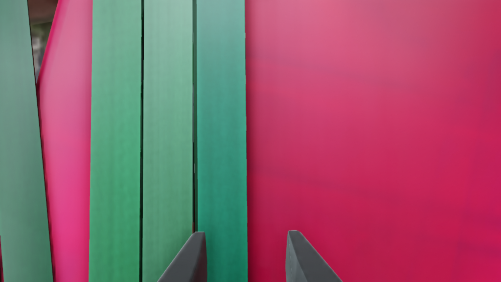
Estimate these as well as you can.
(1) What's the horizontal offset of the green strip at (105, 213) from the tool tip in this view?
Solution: left 44 mm
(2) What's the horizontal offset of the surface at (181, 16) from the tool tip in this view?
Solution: left 20 mm
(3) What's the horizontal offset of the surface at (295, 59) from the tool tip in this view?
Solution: right 19 mm
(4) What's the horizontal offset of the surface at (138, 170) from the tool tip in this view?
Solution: left 34 mm
